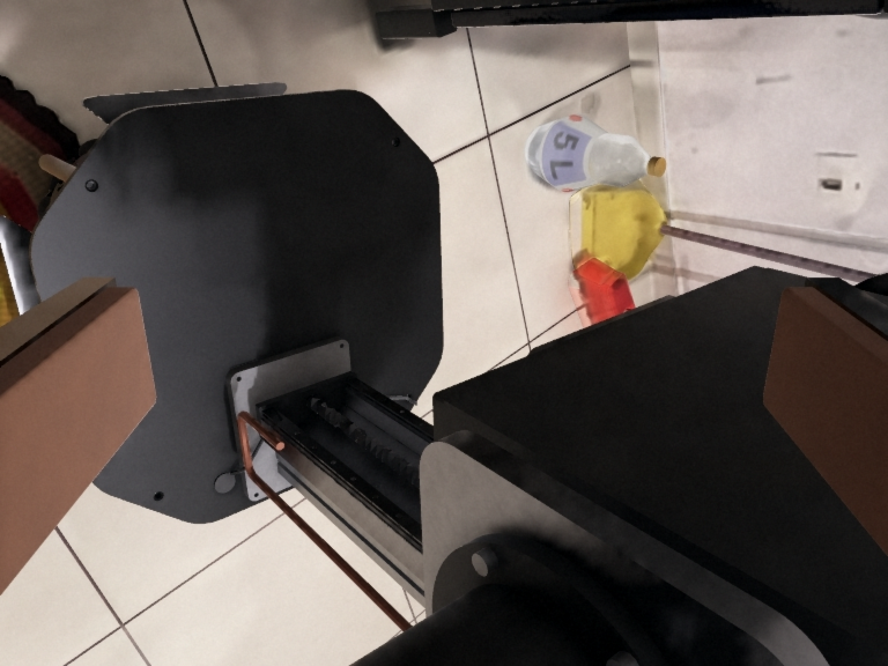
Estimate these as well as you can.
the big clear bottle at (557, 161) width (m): 0.133
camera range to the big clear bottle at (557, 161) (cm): 144.9
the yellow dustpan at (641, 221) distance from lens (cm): 180.9
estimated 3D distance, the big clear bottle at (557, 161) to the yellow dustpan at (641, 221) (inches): 17.7
